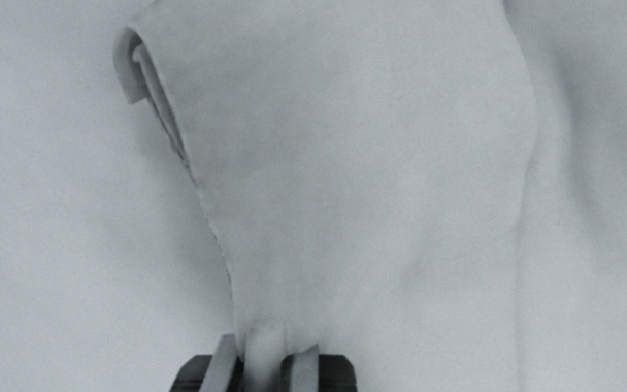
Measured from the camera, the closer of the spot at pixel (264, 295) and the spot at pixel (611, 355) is the spot at pixel (264, 295).
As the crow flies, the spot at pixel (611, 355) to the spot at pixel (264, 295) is 12.2 centimetres.
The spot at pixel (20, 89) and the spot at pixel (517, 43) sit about 13.5 centimetres from each other.
